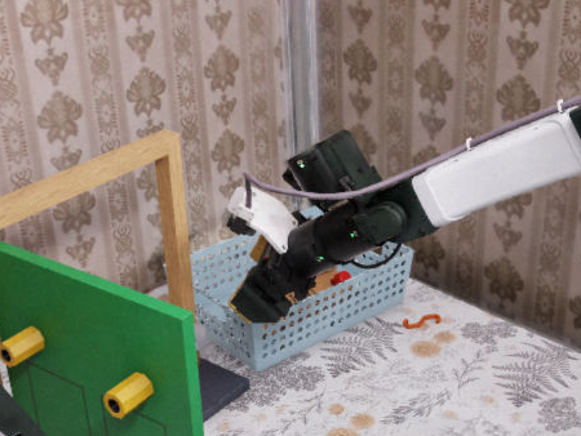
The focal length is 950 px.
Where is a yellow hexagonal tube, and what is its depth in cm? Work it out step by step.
Position in the image: (116, 401)
Edges: (108, 410), (148, 380)
Size in the image = √((148 - 108)² + (410 - 380)²) = 50 px
Physical size ≈ 4.2 cm
Depth = focal length × physical size / size in the image = 950 × 4.2 / 50 = 79.8 cm
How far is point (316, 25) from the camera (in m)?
1.485
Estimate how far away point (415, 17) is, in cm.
133.9
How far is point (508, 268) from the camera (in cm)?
137.2
